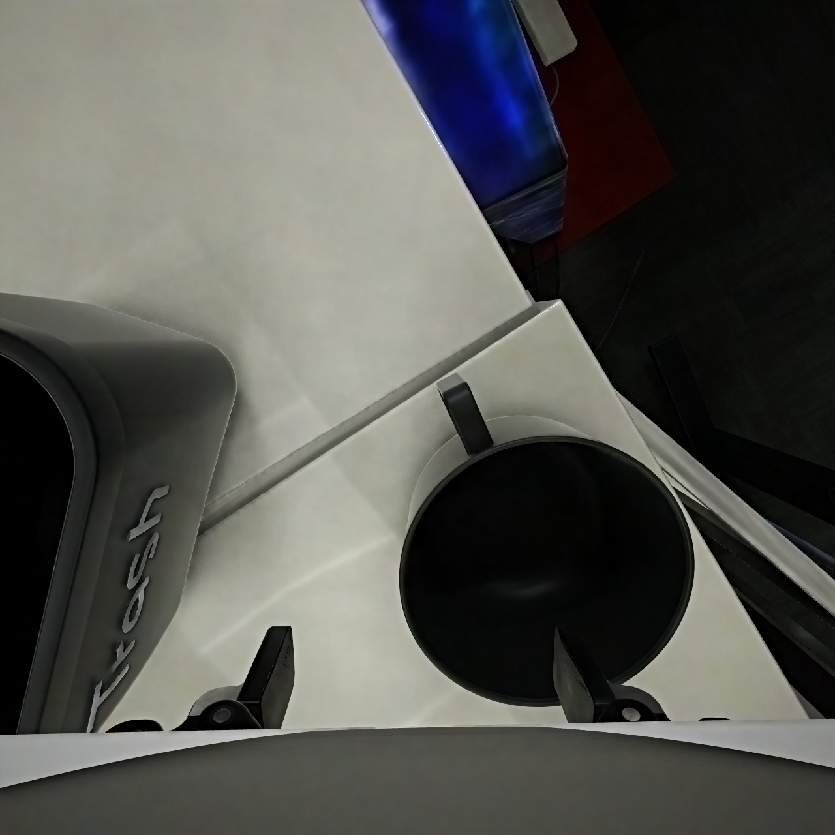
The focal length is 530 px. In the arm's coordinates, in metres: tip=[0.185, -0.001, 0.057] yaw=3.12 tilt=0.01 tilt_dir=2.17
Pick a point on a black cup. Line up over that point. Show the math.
Black cup: at (504, 507)
Spot straight below the gripper: (419, 510)
Offset right in the picture ~ 0.050 m
Offset up in the picture ~ -0.002 m
Picture right, in the arm's axes = (cos(yaw), sin(yaw)) = (cos(3.12), sin(3.12)) = (-1.000, 0.022)
Picture up, in the arm's axes = (-sin(yaw), cos(yaw)) = (-0.022, -1.000)
Move = offset right * picture right + offset up * picture up = 0.050 * (-1.000, 0.022) + (-0.002) * (-0.022, -1.000) = (-0.050, 0.003) m
New position = tip + move = (0.185, -0.001) + (-0.050, 0.003) = (0.135, 0.002) m
Distance to move = sqrt((-0.050)**2 + 0.003**2) = 0.050 m
Already lined up (within 0.02 m)? 0.050 >= 0.02, so no
